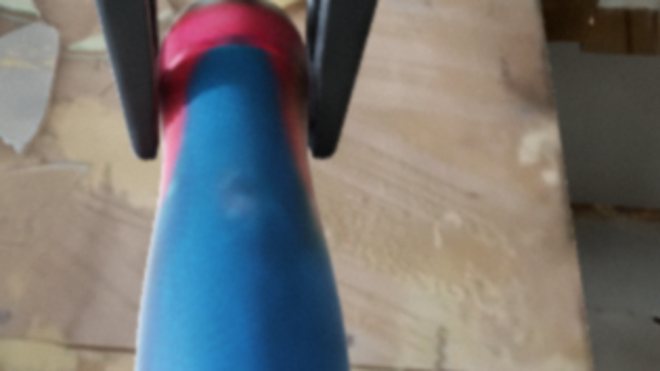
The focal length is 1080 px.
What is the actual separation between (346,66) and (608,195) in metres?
1.38

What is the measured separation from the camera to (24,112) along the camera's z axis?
1.219 ft

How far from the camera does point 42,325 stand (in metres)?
0.32

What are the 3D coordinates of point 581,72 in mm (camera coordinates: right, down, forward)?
(291, -132, 1311)

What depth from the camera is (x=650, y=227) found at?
58.75 inches

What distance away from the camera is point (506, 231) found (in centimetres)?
36.2

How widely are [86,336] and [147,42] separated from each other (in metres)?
0.18

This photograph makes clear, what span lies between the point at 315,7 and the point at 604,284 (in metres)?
1.30

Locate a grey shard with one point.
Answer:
[13,61]

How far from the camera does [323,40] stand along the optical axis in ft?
0.54

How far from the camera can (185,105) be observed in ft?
0.55

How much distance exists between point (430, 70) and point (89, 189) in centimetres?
13.3

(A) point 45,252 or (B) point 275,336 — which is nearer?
(B) point 275,336

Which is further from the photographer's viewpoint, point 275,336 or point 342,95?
point 342,95

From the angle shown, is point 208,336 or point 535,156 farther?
point 535,156

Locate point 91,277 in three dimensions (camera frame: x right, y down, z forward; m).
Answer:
(-0.075, 0.029, 0.336)

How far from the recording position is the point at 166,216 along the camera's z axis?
0.505ft

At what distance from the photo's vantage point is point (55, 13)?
0.41m
